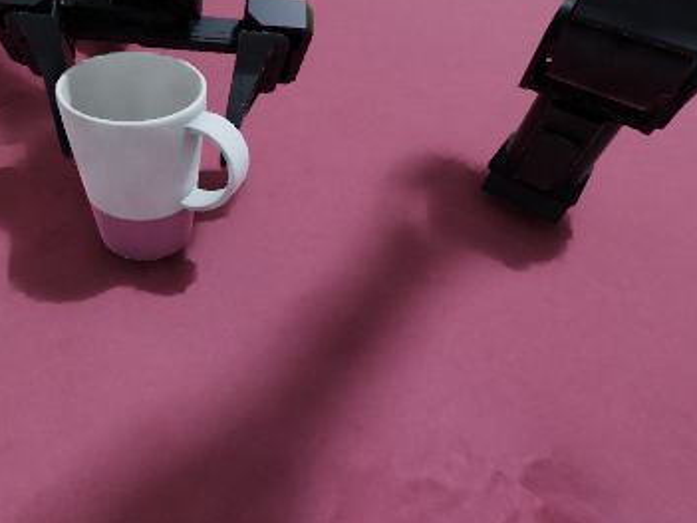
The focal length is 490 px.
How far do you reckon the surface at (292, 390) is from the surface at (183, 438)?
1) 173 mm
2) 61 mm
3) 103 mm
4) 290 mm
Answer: 2
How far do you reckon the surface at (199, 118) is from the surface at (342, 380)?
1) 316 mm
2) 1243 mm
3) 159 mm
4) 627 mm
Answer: 3
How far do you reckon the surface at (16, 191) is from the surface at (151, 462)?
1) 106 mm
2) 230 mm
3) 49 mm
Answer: 2
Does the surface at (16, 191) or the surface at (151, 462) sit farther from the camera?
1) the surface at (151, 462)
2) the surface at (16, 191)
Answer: 2
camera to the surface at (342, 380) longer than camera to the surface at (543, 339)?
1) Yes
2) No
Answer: 2
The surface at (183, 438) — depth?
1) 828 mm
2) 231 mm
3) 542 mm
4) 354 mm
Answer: 2
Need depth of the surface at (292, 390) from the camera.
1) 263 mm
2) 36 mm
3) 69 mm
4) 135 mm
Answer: 1
